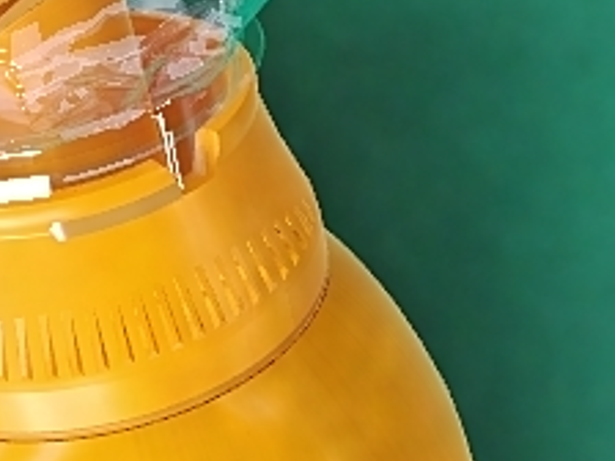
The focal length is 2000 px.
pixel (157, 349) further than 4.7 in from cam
yes
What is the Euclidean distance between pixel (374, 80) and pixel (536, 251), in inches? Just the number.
1.5
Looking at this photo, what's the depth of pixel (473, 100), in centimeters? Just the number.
27.7
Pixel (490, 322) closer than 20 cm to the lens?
no
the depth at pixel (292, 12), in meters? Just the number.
0.265
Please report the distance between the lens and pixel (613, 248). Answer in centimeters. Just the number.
29.4
